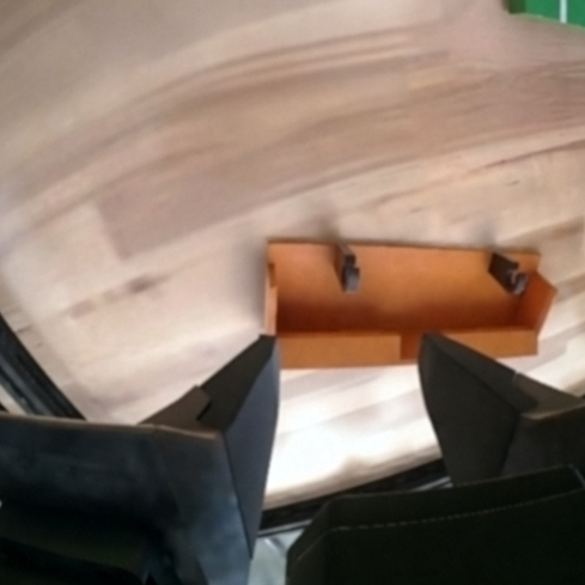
What's the range from the camera to the orange tray seen at column 331, row 280?
roughly 19.5 cm

I'd like to know the distance between the orange tray seen at column 331, row 280 and the spot at column 79, row 384.
roughly 16.2 cm

Which is closer to the camera if you compare the spot at column 427, row 438 and the spot at column 71, row 409?
the spot at column 71, row 409

How far would I have to move to get from the spot at column 381, row 576 to the spot at column 427, row 438 in a straight line?
roughly 29.6 cm

Is the spot at column 79, row 384 less than 12 cm from the camera? Write 1 for yes and 0 for no.
0

Estimate the camera's range to the spot at column 517, row 500.
roughly 2.0 cm

